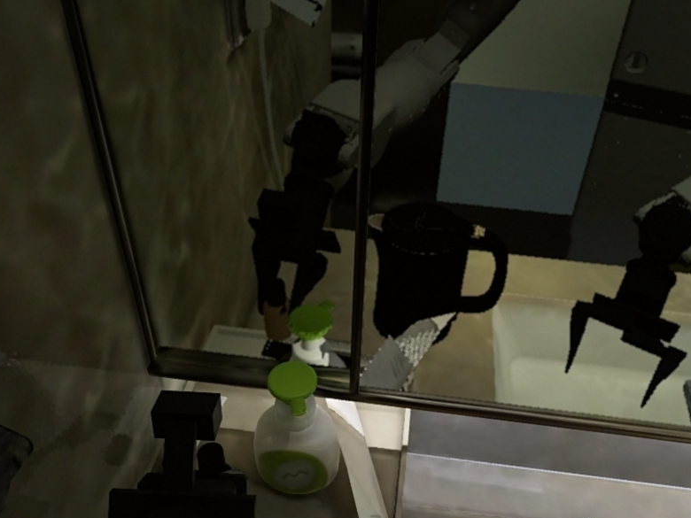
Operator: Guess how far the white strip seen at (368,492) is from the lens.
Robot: 58.0 cm.
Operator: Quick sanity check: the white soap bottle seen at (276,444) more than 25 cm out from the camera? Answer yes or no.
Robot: Yes.
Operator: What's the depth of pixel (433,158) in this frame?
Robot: 42.7 cm.
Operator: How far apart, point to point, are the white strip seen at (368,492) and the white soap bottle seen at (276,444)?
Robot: 9.7 cm.
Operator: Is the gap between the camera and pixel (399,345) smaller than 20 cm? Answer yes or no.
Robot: No.
